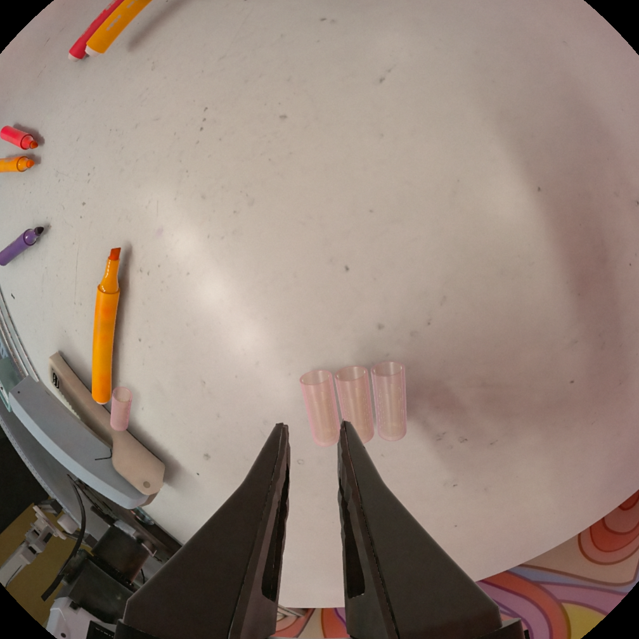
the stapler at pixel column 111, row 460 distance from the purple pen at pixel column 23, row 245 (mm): 193
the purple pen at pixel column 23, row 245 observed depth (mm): 141
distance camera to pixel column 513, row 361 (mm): 119
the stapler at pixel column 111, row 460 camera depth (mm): 156
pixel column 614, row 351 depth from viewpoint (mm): 105
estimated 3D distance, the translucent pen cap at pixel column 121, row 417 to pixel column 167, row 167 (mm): 169
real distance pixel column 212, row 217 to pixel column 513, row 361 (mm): 165
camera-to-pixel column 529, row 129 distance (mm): 86
